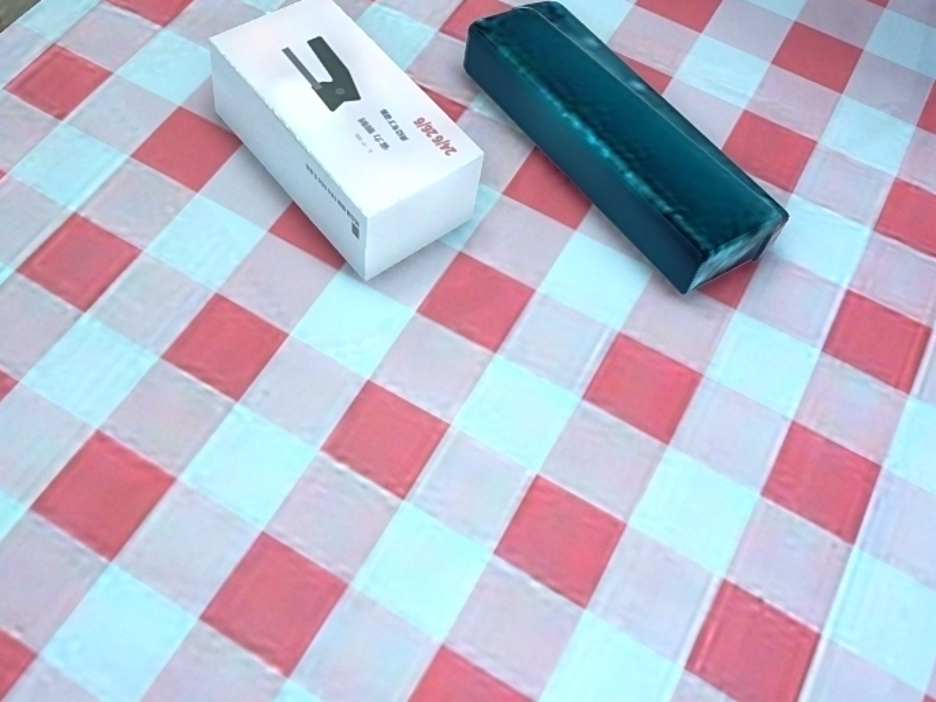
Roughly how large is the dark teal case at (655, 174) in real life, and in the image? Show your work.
Actual span ≈ 17.2 cm
Endpoints: (494, 13), (744, 263)
Span in pixels = √((744 - 494)² + (263 - 13)²) = 354 px
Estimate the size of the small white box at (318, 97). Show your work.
Actual span ≈ 13.4 cm
Endpoints: (250, 20), (440, 236)
Span in pixels = √((440 - 250)² + (236 - 20)²) = 288 px
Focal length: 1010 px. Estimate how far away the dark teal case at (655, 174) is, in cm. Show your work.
Depth = focal length · actual span / span in pixels = 1010 · 17.2 / 354 = 49.1 cm
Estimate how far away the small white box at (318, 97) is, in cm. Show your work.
Depth = focal length · actual span / span in pixels = 1010 · 13.4 / 288 = 47.0 cm
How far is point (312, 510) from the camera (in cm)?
39.7
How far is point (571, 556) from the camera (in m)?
0.392
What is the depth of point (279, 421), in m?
0.416
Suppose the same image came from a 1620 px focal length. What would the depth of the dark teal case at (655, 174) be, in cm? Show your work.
Depth = focal length · actual span / span in pixels = 1620 · 17.2 / 354 = 78.7 cm
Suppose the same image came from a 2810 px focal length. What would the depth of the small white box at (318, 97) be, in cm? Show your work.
Depth = focal length · actual span / span in pixels = 2810 · 13.4 / 288 = 130.7 cm
